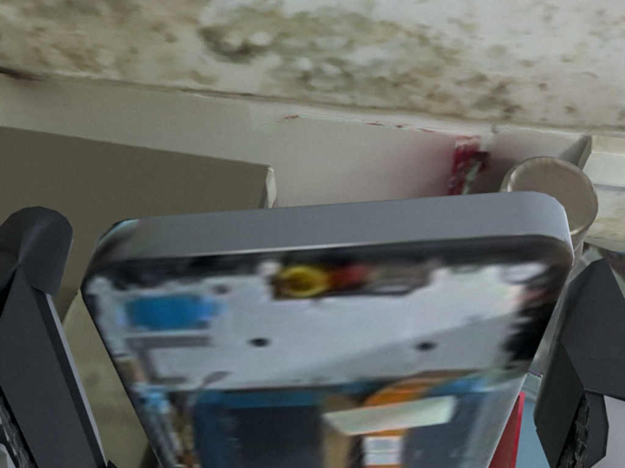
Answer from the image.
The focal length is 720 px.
Operator: So how far away from us is point (304, 223) in this picture in metres?
Robot: 0.111 m
Operator: From where this photo was taken, how far away is point (271, 323) in metres?
Robot: 0.122 m
Operator: If I'm looking through this camera, how far away is point (547, 293) in metres?
Robot: 0.116 m
Operator: Camera-to-point (185, 281) range in metres?
Robot: 0.112 m
Operator: What distance is point (539, 264) from the camera at in metres?
Robot: 0.110 m
Operator: Give the depth of point (93, 453) relative to the camera. Use metres.
Robot: 0.125 m
Operator: need distance point (547, 293) to point (304, 223)
Use metres.
Robot: 0.041 m
